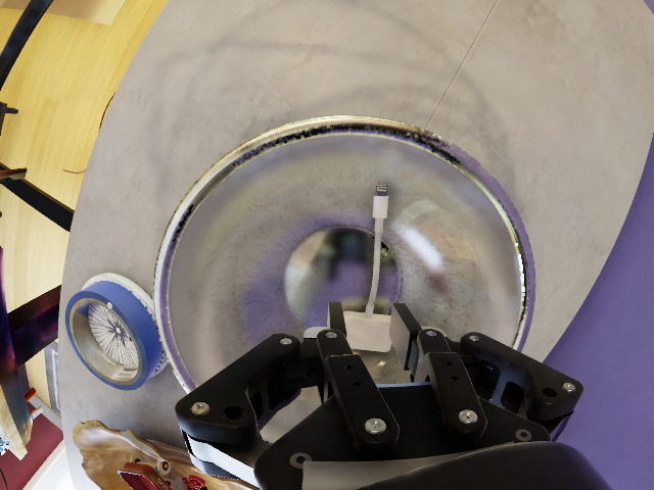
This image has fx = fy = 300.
With respect to the fingers, the white adapter at (373, 336) is located on the right.
Straight-line range from the fingertips to the blue tape at (133, 322): 0.166 m.
Looking through the camera, the white adapter at (373, 336) is about 0.201 m away.
Measured from the fingertips, the point at (201, 67) is 0.199 m away.
The Euclidean distance from the gripper fingertips to the point at (108, 218) is 0.210 m.
